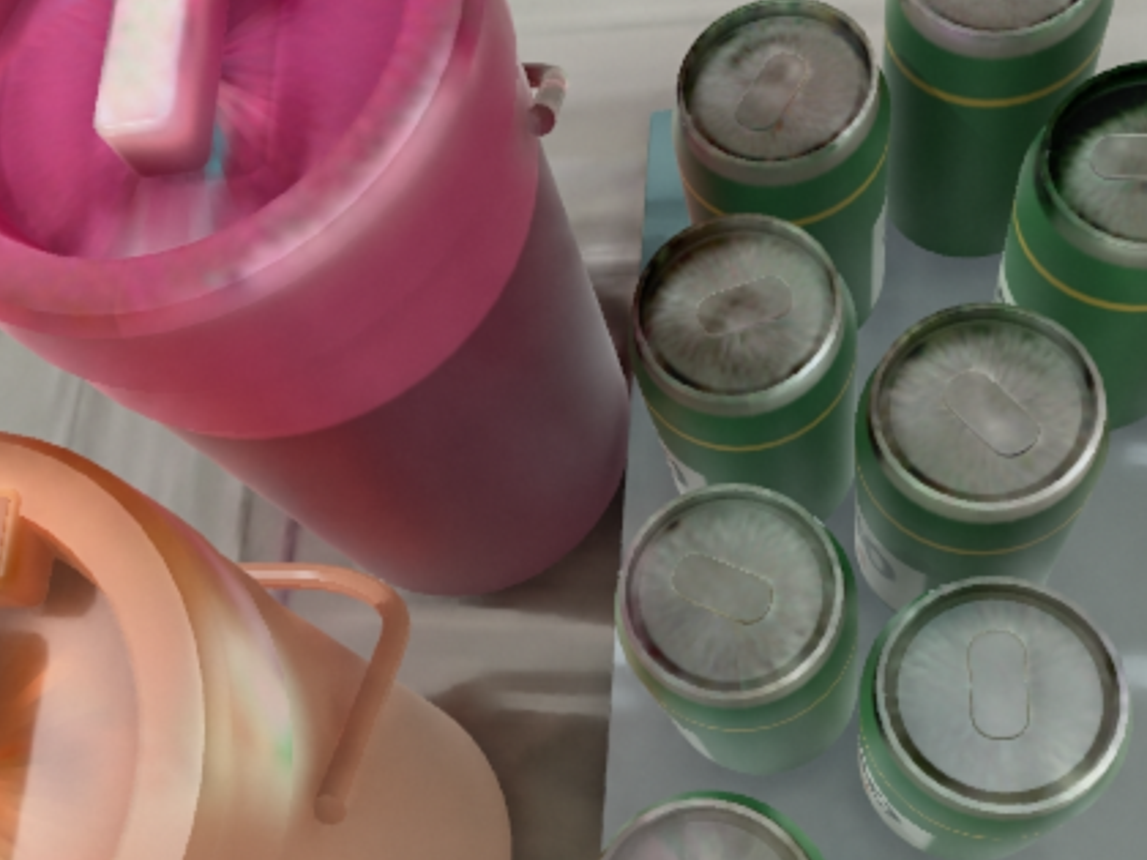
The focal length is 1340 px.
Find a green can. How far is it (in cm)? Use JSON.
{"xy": [943, 733], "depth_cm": 29.0}
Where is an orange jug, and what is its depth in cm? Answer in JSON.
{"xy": [55, 793], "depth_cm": 24.3}
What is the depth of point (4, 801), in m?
0.245
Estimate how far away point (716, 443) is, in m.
0.341
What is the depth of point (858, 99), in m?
0.342
